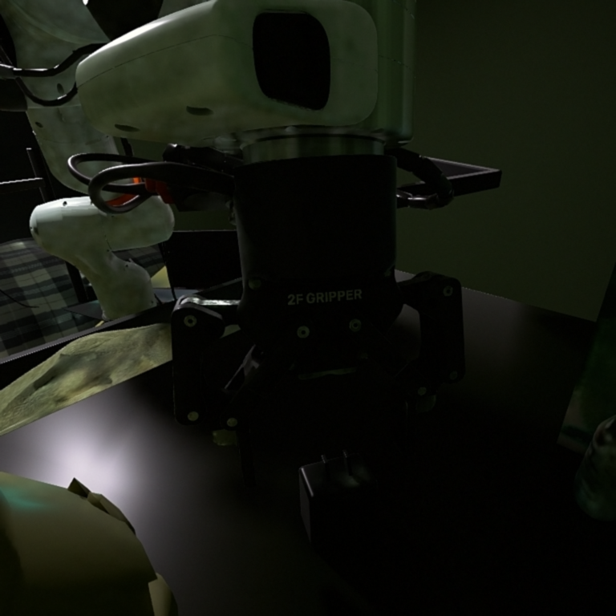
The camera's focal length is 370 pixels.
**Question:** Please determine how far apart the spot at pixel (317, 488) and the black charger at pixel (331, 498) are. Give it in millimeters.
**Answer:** 9 mm

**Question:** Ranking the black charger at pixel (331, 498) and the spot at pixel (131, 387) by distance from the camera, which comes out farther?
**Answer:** the spot at pixel (131, 387)

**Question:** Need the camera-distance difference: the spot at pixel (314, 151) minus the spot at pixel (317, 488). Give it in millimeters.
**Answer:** -65 mm

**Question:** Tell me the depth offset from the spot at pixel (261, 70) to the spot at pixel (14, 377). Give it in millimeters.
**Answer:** 428 mm

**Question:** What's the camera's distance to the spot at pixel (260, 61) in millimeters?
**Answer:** 88 mm

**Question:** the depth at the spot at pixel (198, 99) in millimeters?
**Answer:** 89 mm

